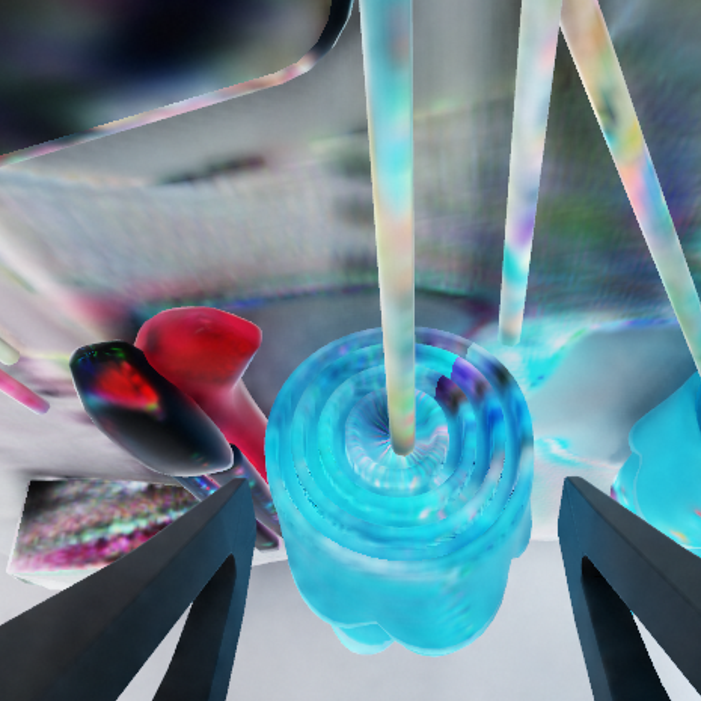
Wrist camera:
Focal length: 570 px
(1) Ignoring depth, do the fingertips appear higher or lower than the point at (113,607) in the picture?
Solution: higher
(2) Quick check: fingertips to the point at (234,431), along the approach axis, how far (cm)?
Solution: 2.2 cm
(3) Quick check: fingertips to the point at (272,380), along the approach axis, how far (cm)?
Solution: 2.9 cm
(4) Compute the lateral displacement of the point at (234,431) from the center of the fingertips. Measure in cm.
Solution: 4.0 cm left
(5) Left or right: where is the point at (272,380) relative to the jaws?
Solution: left
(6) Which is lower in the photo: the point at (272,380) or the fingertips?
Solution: the fingertips
